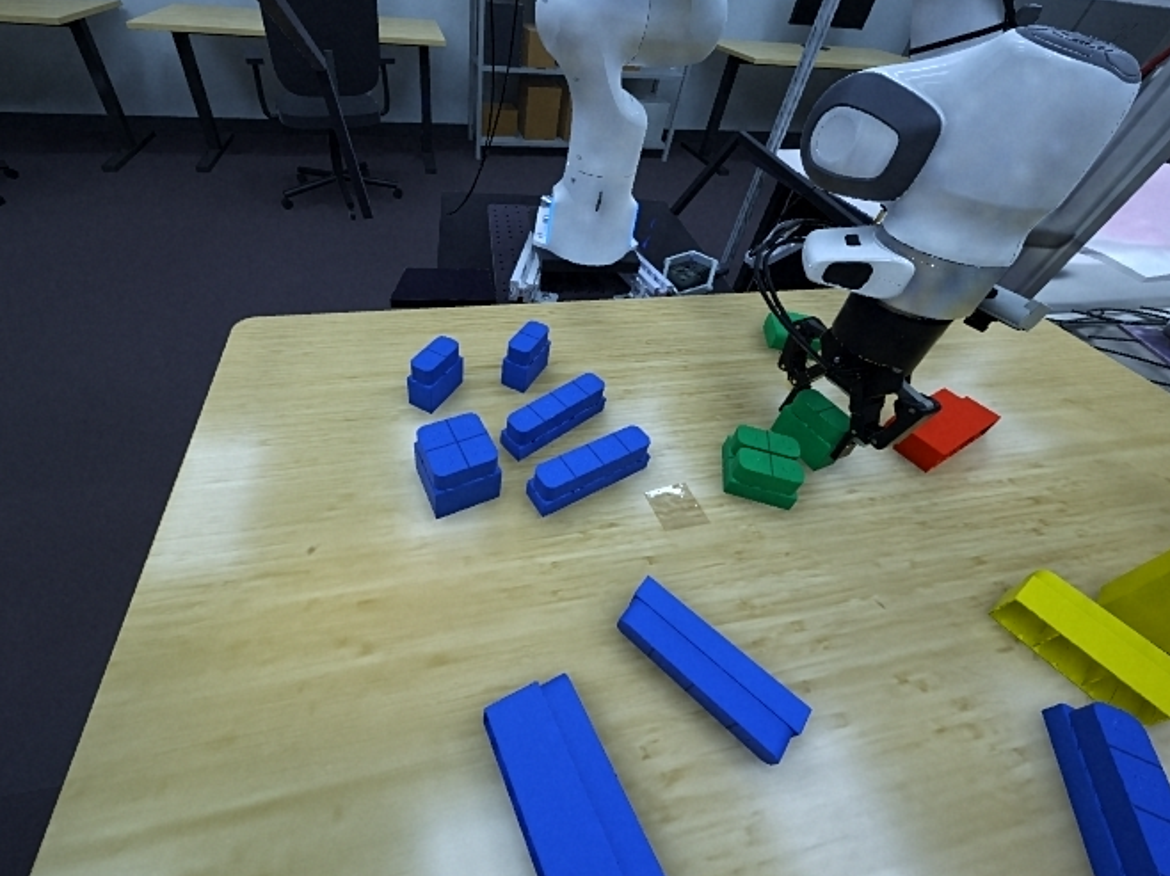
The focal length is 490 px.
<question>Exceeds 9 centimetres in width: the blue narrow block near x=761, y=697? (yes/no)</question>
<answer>no</answer>
